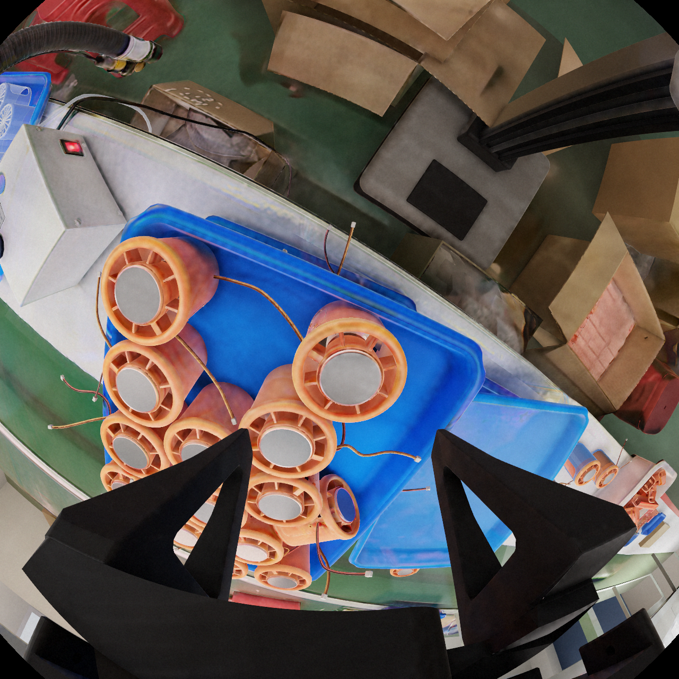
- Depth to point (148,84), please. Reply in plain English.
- Maybe 740 millimeters.
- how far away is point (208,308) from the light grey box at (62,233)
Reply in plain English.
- Best guess: 175 millimeters.
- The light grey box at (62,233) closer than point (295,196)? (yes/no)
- Yes
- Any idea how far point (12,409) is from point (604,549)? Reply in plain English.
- It's about 889 millimeters.
